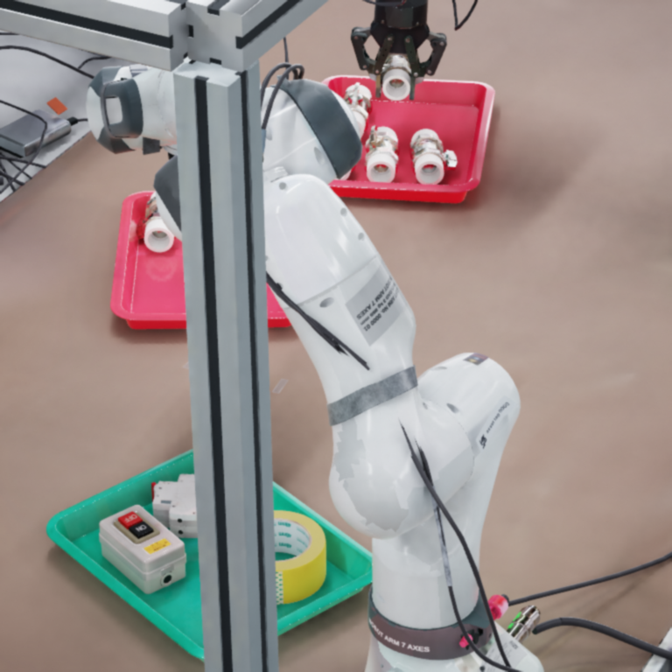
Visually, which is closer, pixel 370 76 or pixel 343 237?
pixel 343 237

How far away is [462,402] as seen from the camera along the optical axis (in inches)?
99.40

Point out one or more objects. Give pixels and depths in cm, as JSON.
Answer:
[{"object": "switch box", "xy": [129, 527], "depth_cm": 292.3}, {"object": "pipe fitting", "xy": [387, 164], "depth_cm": 364.1}]

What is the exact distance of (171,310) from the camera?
133.93 inches

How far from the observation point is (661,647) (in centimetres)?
283.0

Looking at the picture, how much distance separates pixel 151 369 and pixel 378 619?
2.486 ft

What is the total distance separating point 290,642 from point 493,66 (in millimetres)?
1399

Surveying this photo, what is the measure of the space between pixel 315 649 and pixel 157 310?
0.722 meters

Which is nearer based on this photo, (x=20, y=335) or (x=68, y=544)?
(x=68, y=544)

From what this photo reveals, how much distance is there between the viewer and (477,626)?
103.27 inches

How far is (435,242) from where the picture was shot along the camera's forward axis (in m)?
3.542

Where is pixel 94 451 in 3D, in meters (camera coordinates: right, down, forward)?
(-0.297, 0.142, 3.144)

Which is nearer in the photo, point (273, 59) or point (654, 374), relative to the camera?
point (654, 374)

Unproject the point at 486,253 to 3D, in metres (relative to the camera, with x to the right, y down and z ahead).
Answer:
(0.208, -0.114, 3.518)

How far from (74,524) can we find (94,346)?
40.5 cm

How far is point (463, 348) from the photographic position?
10.901 ft

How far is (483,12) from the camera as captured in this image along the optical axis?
413.2 centimetres

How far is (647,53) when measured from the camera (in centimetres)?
400.6
